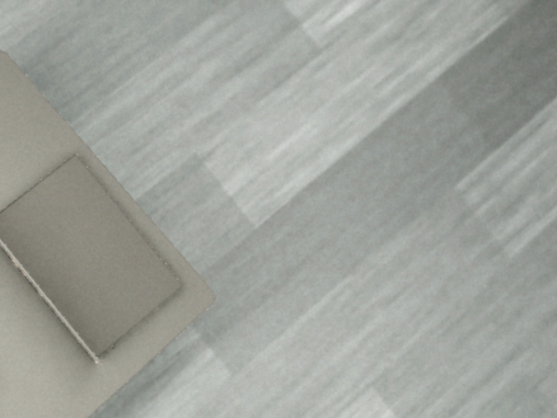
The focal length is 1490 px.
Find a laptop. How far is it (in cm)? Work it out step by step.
Pixel: (90, 301)
Edge pixels: (28, 189), (138, 324)
Span in the image = √((138 − 28)² + (324 − 189)²) = 174 px
Actual span ≈ 34.0 cm
Distance = focal length × actual span ÷ span in the image = 1490 × 34.0 ÷ 174 = 291.1 cm
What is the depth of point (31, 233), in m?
2.891
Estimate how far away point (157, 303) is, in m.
2.933
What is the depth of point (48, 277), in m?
2.883
